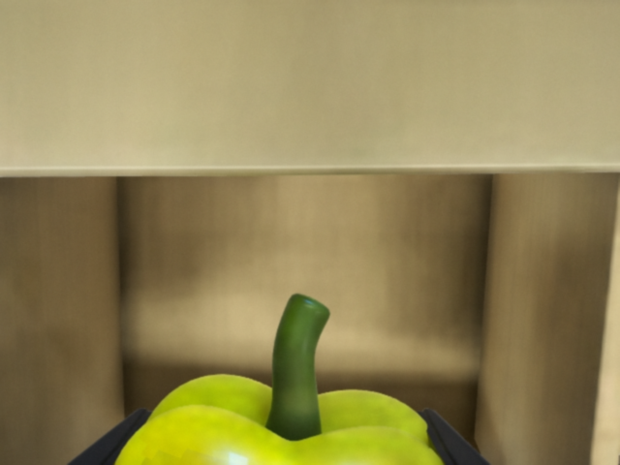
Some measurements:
[INFO] farther of the spot at (16, 448) and the spot at (303, 325): The spot at (16, 448).
[INFO] far object the spot at (553, 392) vs the spot at (336, 22): The spot at (553, 392).
[INFO] distant one of the spot at (538, 234), the spot at (261, 336): The spot at (261, 336).
[INFO] the spot at (277, 97) camera range: 4 inches.
